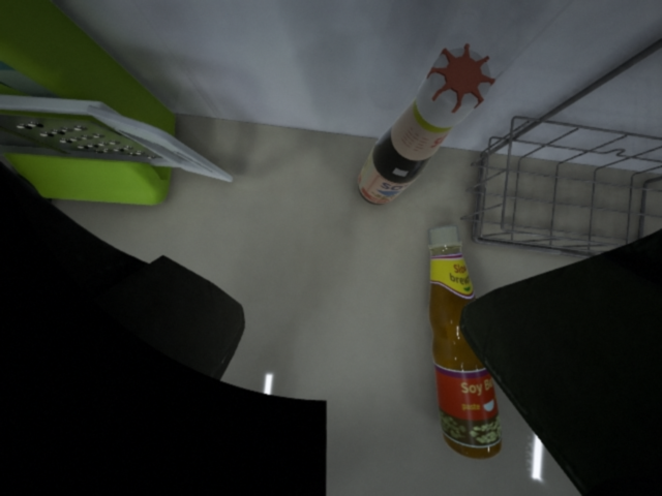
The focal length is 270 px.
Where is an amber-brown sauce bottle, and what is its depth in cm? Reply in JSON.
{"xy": [472, 384], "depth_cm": 25.3}
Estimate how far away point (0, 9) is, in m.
0.144
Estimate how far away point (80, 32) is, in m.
0.189
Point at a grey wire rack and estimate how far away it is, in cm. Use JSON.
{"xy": [653, 47], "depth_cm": 15.2}
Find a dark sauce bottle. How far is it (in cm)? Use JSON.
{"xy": [393, 157], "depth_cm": 19.2}
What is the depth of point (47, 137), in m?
0.224
